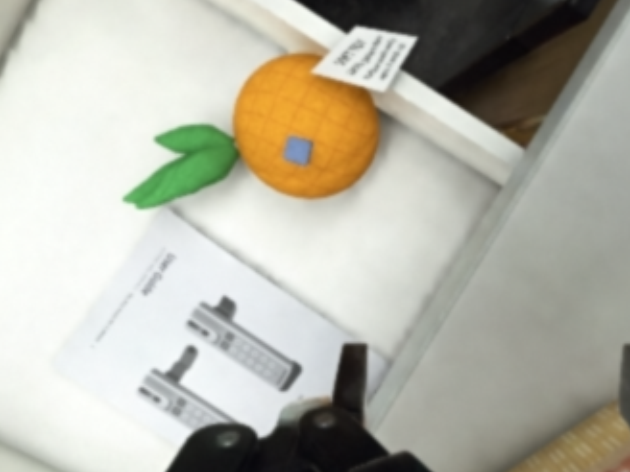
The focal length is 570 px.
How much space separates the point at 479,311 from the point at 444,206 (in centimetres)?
16.6

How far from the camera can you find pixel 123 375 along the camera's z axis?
0.455m

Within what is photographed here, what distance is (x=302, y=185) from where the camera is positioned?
369 millimetres

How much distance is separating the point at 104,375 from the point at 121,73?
227mm

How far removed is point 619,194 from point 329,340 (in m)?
0.246

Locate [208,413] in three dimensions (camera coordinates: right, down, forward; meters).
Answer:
(-0.081, 0.139, 0.457)

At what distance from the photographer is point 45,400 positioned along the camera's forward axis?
46.3 cm

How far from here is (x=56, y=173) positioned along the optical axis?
1.447ft

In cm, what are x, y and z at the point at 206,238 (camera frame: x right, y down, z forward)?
(-7.8, 0.2, 43.3)

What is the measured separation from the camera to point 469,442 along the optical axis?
28.9cm

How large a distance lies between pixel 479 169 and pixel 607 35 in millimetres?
161

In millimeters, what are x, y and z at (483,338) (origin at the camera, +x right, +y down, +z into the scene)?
(87, 53, 283)

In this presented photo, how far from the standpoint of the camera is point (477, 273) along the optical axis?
0.279 meters

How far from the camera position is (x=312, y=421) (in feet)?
0.374

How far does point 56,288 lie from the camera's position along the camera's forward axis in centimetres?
45.2

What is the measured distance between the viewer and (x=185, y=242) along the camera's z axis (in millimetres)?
437
